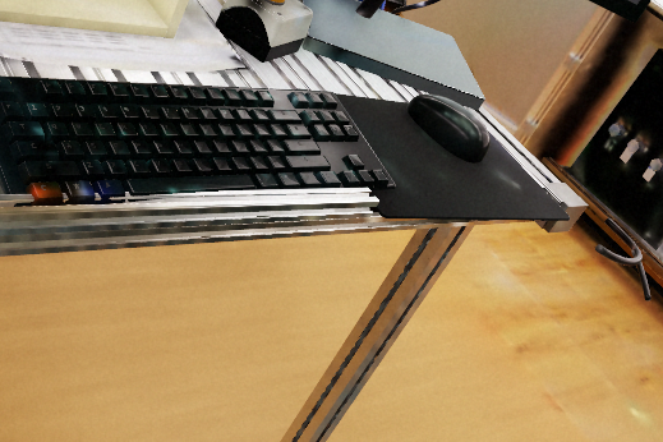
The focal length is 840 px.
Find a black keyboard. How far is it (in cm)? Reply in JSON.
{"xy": [185, 130], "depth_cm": 66.7}
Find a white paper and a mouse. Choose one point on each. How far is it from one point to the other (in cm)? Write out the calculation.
White paper: pixel (201, 50), depth ≈ 83.7 cm
Mouse: pixel (463, 139), depth ≈ 88.2 cm
Gap across the image ≈ 28.4 cm
Depth gap = 88.2 − 83.7 = 4.5 cm
Straight-line distance = √(gap across the image² + depth gap²) = √(28.4² + 4.5²) = 28.8 cm
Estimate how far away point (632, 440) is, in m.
1.90
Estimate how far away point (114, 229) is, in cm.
58.3
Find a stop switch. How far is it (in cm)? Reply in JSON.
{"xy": [279, 30], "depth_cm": 86.7}
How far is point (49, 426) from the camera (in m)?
1.30
